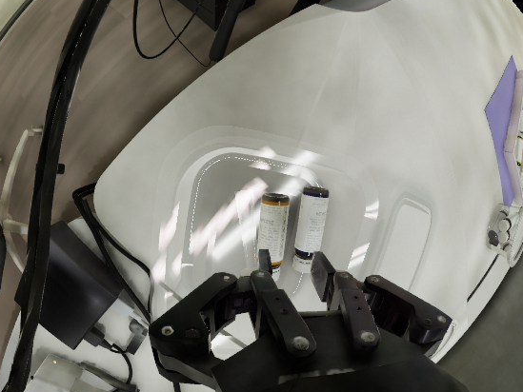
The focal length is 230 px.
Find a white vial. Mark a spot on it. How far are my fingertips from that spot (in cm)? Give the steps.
Where the fingertips would meet: at (287, 261), depth ≈ 17.1 cm
White vial: at (271, 237), depth ≈ 19.3 cm
Ahead = object depth − fingertip depth = 19.3 − 17.1 = 2.2 cm
Right of the fingertips ≈ -1.0 cm
Down from the fingertips ≈ -1.6 cm
Distance = √(ahead² + right² + down²) = √(2.2² + (-1.0)² + (-1.6)²) = 2.9 cm
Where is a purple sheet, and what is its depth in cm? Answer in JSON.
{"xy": [495, 124], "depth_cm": 23.0}
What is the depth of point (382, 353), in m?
0.066
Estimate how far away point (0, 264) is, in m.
0.478
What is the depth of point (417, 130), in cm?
21.4
